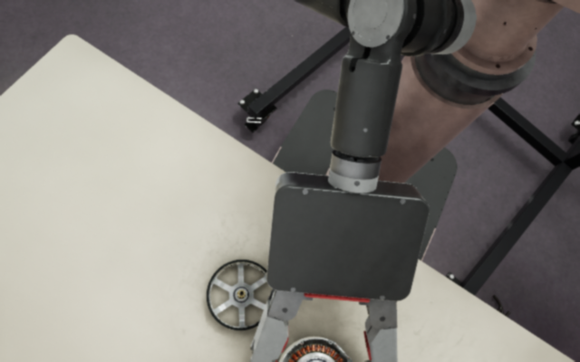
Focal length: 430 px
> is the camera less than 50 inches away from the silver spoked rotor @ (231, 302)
Yes.
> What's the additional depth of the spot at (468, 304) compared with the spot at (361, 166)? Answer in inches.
Approx. 8.1 inches.
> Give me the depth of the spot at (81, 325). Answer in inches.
Approx. 20.5 inches.
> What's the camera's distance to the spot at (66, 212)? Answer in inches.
Approx. 22.2 inches.
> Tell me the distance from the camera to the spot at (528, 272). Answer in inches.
Approx. 57.2 inches.
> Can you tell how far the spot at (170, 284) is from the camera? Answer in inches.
Approx. 21.6 inches.
